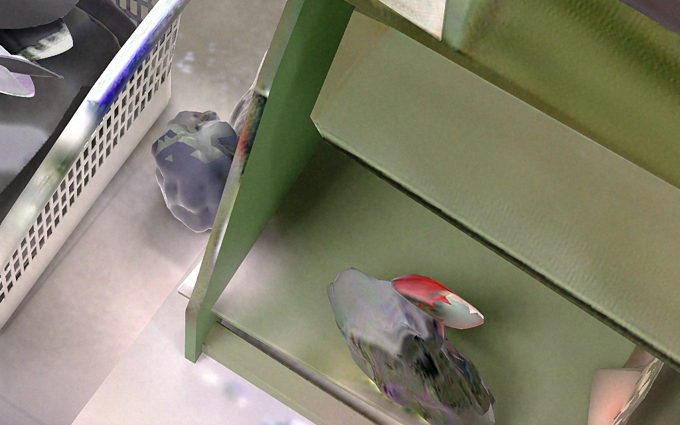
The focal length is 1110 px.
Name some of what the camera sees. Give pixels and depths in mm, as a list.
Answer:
- white perforated basket [156,32]: 1009 mm

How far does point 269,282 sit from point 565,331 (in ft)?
0.966

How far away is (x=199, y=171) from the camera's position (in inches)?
42.00

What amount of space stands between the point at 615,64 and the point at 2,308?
0.682 meters

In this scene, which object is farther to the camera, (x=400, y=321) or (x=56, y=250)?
(x=56, y=250)

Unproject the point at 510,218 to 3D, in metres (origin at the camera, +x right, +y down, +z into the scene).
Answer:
(0.123, 0.005, 0.801)

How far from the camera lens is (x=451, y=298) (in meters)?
0.938

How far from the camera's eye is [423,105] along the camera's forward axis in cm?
80.9

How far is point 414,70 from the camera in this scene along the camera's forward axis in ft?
2.647

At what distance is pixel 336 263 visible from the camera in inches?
43.45

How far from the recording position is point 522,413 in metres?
1.048

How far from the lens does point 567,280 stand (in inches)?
31.73

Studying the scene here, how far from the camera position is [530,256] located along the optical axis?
81.1 cm

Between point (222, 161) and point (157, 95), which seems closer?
point (222, 161)

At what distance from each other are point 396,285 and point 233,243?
0.160 m

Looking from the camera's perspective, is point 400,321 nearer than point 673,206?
No

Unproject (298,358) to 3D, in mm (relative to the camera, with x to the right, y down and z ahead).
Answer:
(-39, 138, 1052)

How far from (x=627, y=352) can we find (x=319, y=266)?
1.025ft
